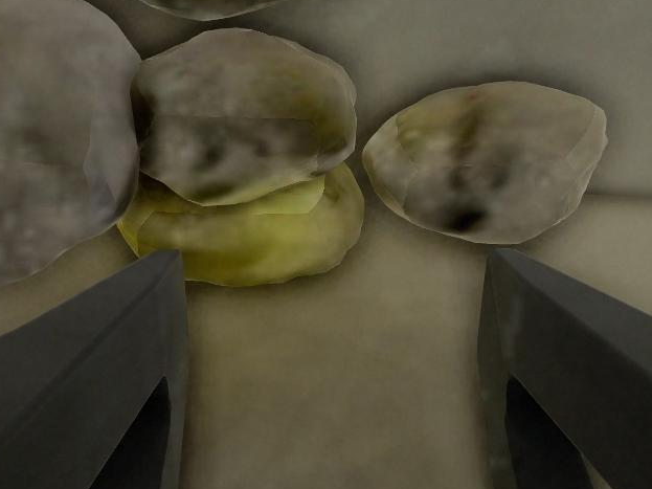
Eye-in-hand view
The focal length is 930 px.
Input: What is the distance between the surface at [4, 309] and the surface at [208, 97], measured point to point?
Output: 3.9 cm
Input: What is the Euclidean distance between the surface at [308, 30] and the surface at [330, 243]?
Output: 2.5 cm
Input: What's the depth to the surface at [208, 97]?
Output: 9.4 cm
Input: The surface at [178, 203] and the surface at [577, 285]: which is further from the camera?
Output: the surface at [178, 203]
Input: How far back from the lens is the surface at [308, 30]?
Output: 10.2 cm
Input: distance from the surface at [247, 384] to the surface at [577, 285]?
Output: 4.3 cm
Input: What's the range from the camera to the surface at [330, 243]?
Output: 11.0 cm
Input: Could you estimate how far the surface at [247, 384] is from the camera?
Output: 10.9 cm
